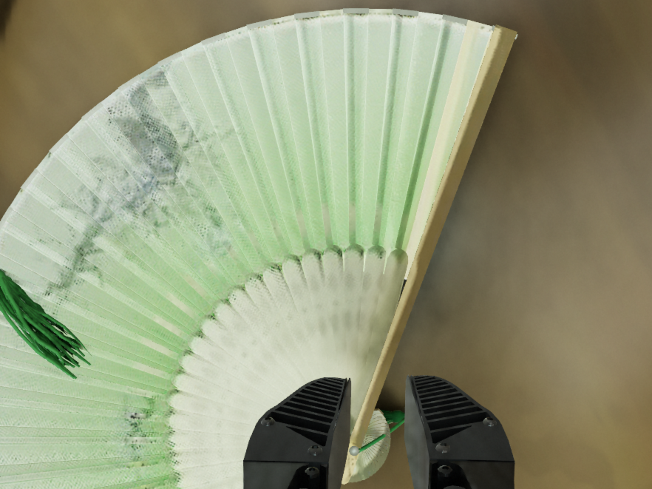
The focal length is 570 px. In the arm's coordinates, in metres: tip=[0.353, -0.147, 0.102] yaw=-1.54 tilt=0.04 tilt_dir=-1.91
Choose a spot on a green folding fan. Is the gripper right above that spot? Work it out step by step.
Green folding fan: at (12, 299)
Spot straight below the gripper: (374, 357)
Error right in the image ≈ -0.161 m
Error up in the image ≈ 0.026 m
Image right, in the arm's axes = (cos(yaw), sin(yaw)) = (cos(-1.54), sin(-1.54)) = (0.031, -1.000)
Image up, in the arm's axes = (-sin(yaw), cos(yaw)) = (1.000, 0.031)
Move = error right · image right + error up · image up = -0.161 · (0.031, -1.000) + 0.026 · (1.000, 0.031) = (0.021, 0.162) m
Goal = tip + move = (0.353, -0.147) + (0.021, 0.162) = (0.374, 0.015) m
Distance to move = √(0.021² + 0.162²) = 0.163 m
Lined up (within 0.02 m)? 0.163 ≥ 0.02, so no
